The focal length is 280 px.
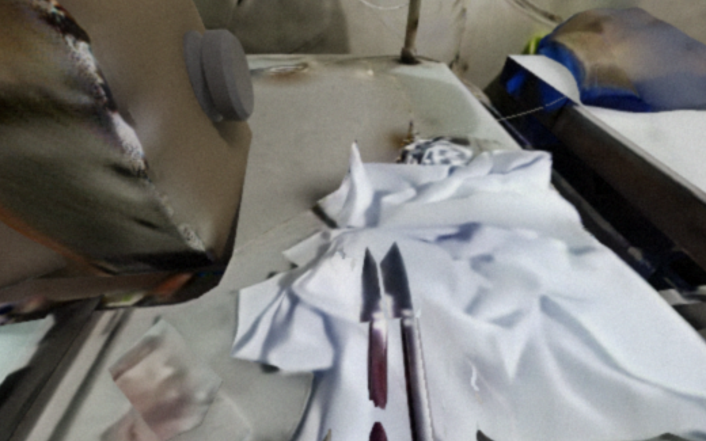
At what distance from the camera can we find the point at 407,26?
376 mm

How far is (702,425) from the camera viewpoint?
10.1 cm

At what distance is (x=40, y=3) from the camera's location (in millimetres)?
84

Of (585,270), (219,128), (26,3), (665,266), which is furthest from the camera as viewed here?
(665,266)

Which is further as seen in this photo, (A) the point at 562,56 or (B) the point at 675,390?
(A) the point at 562,56

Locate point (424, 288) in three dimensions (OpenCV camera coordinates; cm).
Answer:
(3.7, 3.5, 14.2)

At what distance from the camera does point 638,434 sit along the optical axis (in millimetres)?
100

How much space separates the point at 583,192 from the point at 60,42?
2.300 ft

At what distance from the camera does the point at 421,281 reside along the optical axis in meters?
0.144

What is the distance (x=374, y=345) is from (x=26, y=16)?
0.157 metres

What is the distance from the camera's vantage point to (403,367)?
0.385ft

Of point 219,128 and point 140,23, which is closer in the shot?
point 140,23

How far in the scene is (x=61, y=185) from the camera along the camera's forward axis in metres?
0.118

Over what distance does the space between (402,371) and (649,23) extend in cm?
52.7

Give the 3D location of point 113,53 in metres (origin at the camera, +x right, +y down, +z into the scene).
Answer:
(-0.084, -0.058, 0.101)

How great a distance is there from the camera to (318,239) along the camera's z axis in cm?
17.5

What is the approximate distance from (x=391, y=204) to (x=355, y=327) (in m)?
0.081
